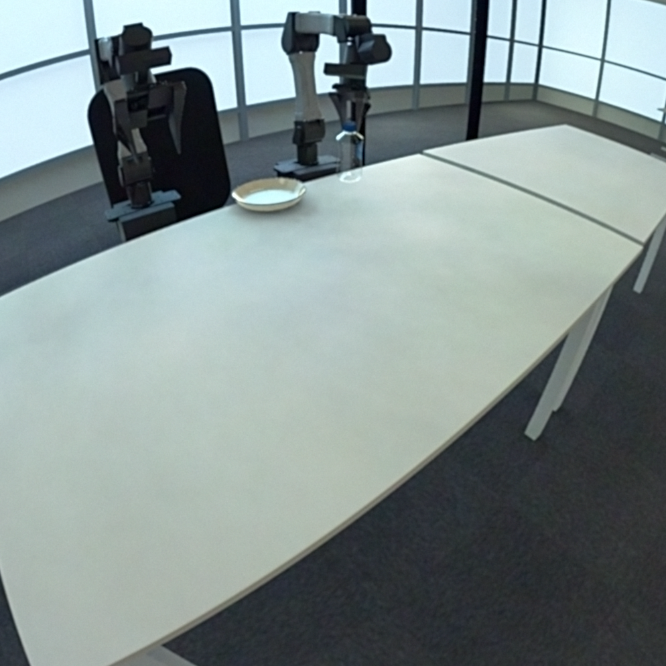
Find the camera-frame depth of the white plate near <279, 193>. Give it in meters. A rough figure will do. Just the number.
1.09
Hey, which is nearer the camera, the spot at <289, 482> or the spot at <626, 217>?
spot at <289, 482>
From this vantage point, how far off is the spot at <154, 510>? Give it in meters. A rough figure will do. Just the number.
0.43
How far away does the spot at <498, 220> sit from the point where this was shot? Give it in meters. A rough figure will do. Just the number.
1.01
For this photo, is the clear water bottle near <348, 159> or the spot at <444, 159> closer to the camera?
clear water bottle near <348, 159>
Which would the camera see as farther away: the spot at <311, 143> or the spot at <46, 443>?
spot at <311, 143>
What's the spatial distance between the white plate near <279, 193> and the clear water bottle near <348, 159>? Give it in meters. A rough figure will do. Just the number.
0.20
